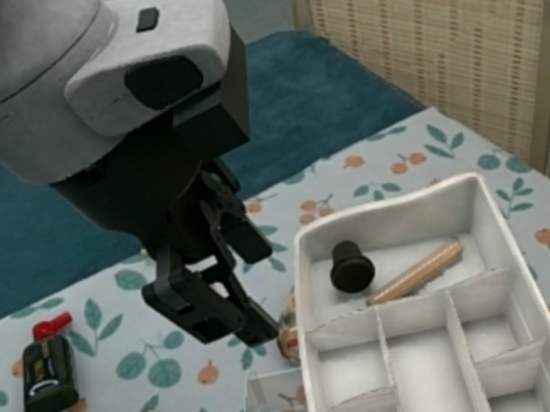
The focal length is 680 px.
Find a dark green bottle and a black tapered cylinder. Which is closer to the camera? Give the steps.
Dark green bottle: at (47, 399), depth ≈ 61.8 cm
Black tapered cylinder: at (352, 261), depth ≈ 45.3 cm
Compare the depths: 45.3 < 61.8
Closer: black tapered cylinder
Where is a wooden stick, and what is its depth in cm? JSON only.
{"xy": [449, 251], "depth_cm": 47.6}
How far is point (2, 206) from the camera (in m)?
0.875
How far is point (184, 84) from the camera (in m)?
0.304
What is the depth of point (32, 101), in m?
0.286
